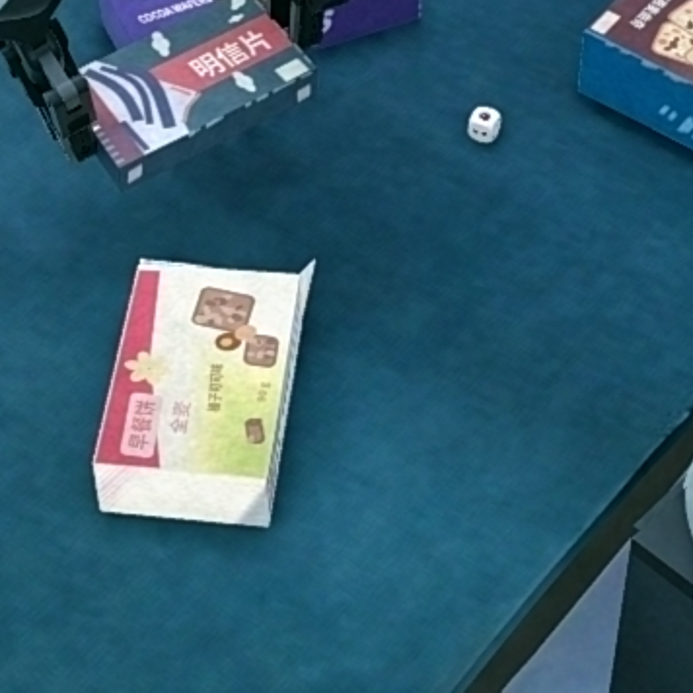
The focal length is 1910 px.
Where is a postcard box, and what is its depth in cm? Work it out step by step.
Position in the image: (230, 72)
Endpoints: (95, 133), (287, 38)
Span in the image = sqrt((287 - 95)^2 + (133 - 38)^2) = 214 px
Physical span ≈ 14.2 cm
Distance from the camera = focal length * physical span / span in the image = 1910 * 14.2 / 214 = 126.7 cm
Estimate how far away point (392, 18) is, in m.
1.40
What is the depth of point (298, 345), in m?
1.20
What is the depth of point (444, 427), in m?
1.15
